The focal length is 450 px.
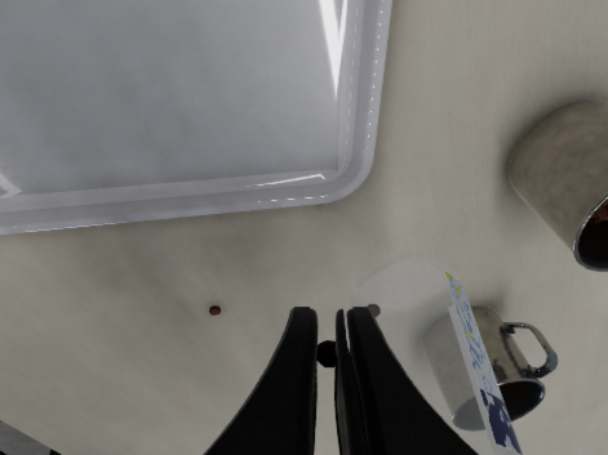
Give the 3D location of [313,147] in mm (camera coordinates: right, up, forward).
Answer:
(6, 48, 273)

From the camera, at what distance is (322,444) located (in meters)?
0.541

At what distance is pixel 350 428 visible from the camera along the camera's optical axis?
0.243 ft

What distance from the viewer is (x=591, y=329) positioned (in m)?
0.475

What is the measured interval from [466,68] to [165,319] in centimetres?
27.7

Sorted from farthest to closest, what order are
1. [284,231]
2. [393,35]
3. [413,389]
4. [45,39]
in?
[284,231]
[393,35]
[45,39]
[413,389]

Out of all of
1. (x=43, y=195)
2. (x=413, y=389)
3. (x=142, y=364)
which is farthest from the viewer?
(x=142, y=364)

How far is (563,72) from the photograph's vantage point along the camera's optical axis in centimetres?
27.2

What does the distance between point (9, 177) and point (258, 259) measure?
0.160 metres

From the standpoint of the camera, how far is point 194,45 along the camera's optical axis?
0.224m

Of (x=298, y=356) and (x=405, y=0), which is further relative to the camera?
(x=405, y=0)

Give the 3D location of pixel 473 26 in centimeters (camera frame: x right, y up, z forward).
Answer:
(9.3, 11.0, 24.4)

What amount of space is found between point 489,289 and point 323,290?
155mm

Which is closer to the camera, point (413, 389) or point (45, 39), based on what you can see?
point (413, 389)

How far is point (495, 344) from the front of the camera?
1.234 feet

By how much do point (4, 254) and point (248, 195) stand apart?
0.529 ft

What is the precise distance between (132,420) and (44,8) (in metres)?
0.374

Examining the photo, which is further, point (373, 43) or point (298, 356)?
point (373, 43)

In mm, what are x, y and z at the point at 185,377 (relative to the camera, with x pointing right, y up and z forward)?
(-107, -135, 408)

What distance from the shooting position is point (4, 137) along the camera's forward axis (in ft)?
0.783

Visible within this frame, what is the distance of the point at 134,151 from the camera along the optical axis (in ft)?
0.838

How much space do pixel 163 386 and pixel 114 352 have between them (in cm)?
6.5

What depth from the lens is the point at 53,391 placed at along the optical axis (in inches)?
15.33
